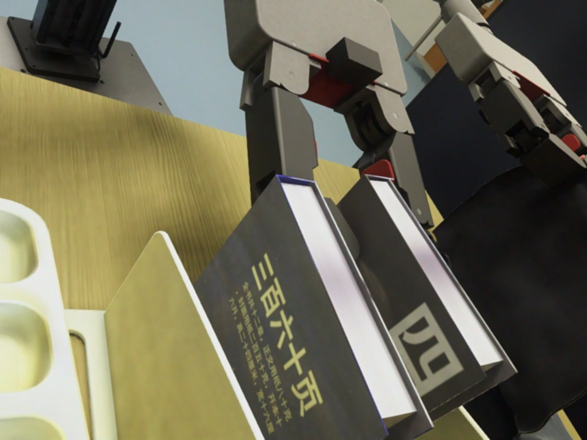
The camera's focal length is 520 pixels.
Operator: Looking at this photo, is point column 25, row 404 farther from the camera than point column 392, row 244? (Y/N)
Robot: N.
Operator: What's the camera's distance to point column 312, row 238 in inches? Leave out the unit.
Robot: 11.9
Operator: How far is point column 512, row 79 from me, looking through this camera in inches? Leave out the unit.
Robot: 25.5
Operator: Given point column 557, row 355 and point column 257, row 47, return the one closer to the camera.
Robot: point column 257, row 47
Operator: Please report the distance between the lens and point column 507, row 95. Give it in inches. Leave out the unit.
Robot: 24.1
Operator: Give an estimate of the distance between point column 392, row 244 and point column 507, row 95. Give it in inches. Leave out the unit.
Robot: 13.8
